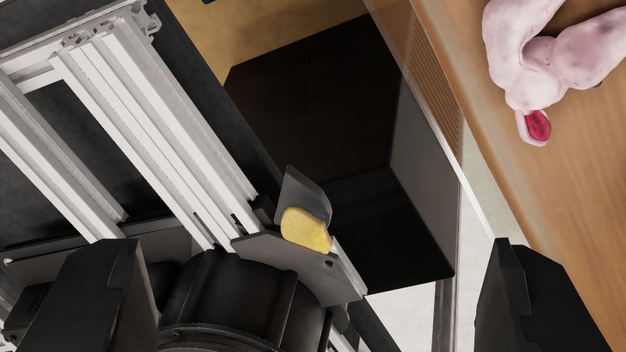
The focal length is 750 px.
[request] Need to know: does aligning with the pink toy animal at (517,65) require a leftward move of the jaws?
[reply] No
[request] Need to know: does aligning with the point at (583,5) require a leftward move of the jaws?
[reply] No
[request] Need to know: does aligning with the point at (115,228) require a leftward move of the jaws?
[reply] Yes
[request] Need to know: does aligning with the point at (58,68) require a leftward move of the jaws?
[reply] Yes
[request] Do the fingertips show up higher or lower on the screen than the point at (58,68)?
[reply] Lower
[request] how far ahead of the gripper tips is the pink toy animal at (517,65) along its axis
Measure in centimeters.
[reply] 15.9
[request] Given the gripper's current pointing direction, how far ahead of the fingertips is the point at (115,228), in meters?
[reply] 0.208
